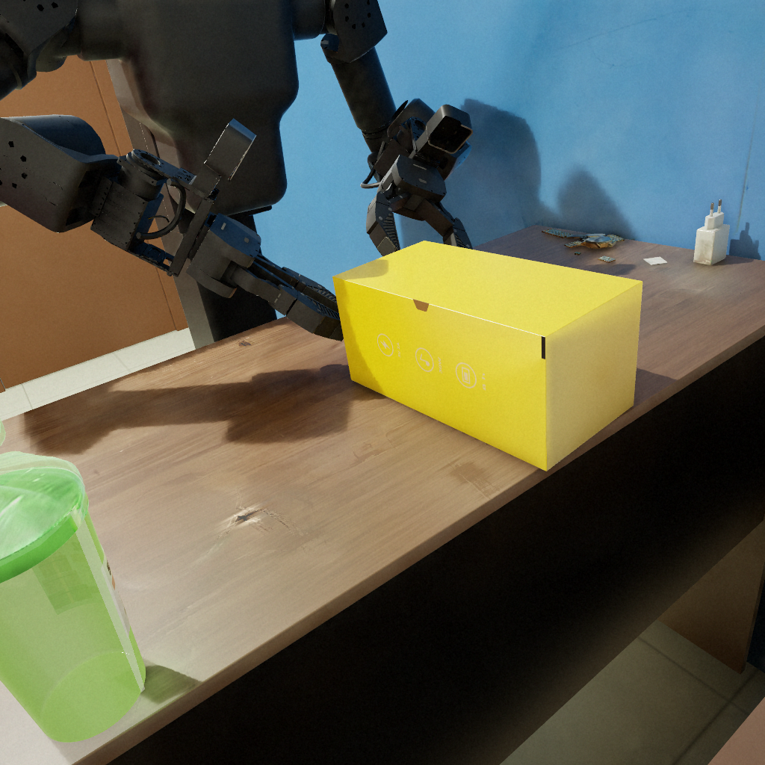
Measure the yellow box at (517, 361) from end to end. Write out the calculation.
Physical span ≈ 29.5 cm
Edge pixels: (342, 329), (634, 383)
Span in pixels = √((634 − 342)² + (383 − 329)²) = 297 px
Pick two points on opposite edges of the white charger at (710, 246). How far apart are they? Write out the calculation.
Physical span ≈ 7.2 cm
Edge pixels: (708, 265), (715, 212)
Span in pixels = √((715 − 708)² + (265 − 212)²) = 53 px
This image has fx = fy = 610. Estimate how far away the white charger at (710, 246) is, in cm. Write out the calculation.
Depth = focal length × physical span / span in pixels = 610 × 7.2 / 53 = 82.9 cm
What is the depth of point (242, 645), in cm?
39.4
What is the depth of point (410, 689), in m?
0.55
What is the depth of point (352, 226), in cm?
172.2
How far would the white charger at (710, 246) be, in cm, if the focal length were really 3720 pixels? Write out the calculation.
Depth = focal length × physical span / span in pixels = 3720 × 7.2 / 53 = 505.4 cm
